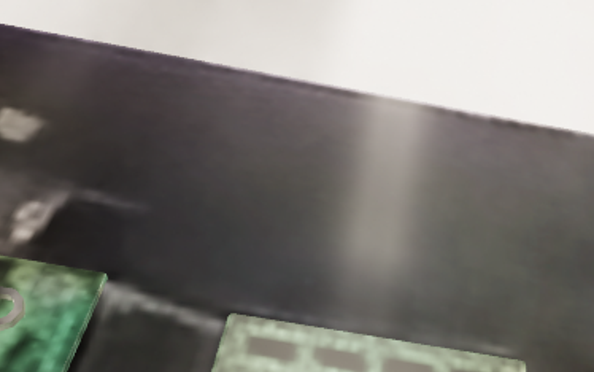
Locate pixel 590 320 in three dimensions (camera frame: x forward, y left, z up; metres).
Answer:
(0.117, -0.050, -0.023)

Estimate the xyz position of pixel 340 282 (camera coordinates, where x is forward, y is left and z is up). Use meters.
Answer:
(0.121, -0.007, -0.016)

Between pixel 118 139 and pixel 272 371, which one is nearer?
pixel 272 371

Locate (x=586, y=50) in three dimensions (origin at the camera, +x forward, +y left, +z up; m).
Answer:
(0.274, -0.111, 0.053)

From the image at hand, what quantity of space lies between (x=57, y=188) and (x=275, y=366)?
0.052 m

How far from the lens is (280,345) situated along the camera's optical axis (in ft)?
0.355

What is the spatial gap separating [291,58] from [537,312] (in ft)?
0.542

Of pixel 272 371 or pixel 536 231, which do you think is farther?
pixel 536 231

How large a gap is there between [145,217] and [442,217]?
52mm

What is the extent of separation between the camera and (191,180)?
13.6cm

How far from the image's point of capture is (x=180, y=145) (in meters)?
0.141

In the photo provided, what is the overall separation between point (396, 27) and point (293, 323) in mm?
190

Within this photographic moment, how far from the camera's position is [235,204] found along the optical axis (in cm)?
13.2

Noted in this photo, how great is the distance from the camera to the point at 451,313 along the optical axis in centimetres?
11.7

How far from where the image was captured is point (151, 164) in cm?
13.8

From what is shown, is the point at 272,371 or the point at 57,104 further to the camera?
the point at 57,104

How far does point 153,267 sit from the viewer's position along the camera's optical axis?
4.80 inches

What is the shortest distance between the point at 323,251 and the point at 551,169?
52 mm

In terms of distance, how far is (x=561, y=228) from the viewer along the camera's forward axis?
0.431 ft

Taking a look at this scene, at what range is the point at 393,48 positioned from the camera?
0.885 ft

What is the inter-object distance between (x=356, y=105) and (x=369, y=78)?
0.355 ft
